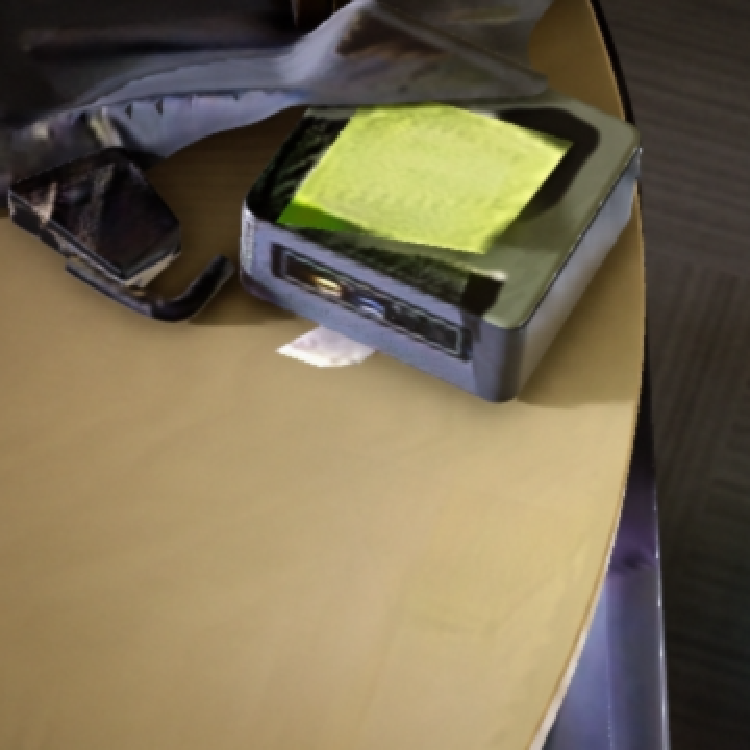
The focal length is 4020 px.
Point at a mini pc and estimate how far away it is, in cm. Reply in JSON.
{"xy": [426, 251], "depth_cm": 146.3}
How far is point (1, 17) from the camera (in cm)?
156.9
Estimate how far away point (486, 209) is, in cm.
147.3
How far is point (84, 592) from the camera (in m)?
1.418
